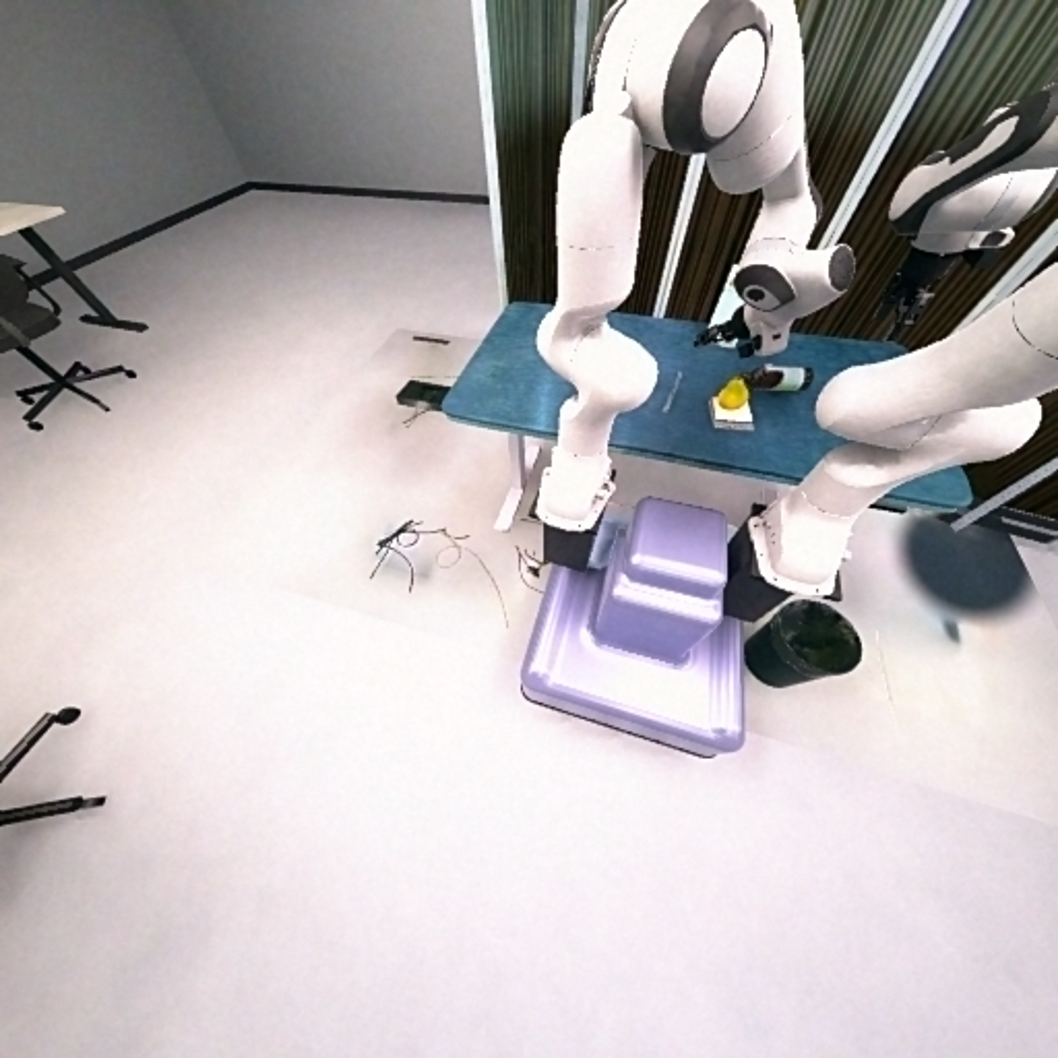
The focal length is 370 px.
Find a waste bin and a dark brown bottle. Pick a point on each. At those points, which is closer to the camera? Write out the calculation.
Waste bin: at (806, 649), depth ≈ 130.3 cm
Dark brown bottle: at (775, 375), depth ≈ 107.8 cm
Comparison: 107.8 < 130.3
Closer: dark brown bottle
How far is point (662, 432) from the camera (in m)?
1.038
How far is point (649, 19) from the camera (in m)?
0.362
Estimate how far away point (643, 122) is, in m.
0.405
